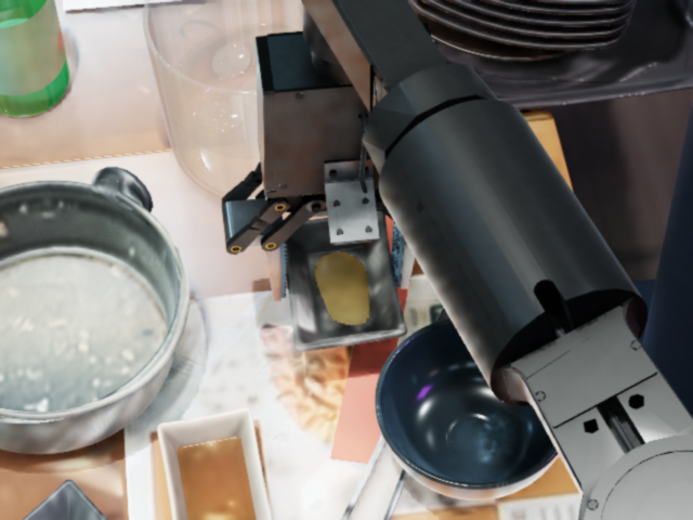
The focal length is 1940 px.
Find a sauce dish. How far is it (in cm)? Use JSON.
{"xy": [220, 460], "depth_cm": 114.6}
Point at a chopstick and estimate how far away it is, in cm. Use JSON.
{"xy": [351, 507], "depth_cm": 113.3}
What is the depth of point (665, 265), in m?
1.361
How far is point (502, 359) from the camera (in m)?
0.716
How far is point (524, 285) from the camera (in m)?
0.711
